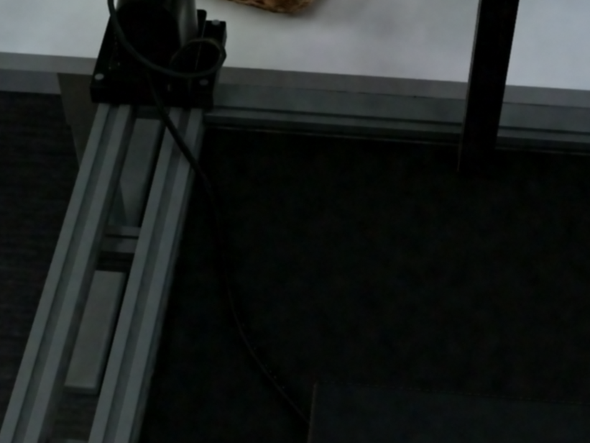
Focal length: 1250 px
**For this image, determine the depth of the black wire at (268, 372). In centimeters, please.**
99.8

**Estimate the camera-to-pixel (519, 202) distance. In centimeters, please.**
112.6

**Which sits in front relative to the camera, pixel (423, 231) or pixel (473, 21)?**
pixel (423, 231)

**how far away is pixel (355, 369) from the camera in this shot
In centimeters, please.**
100.9

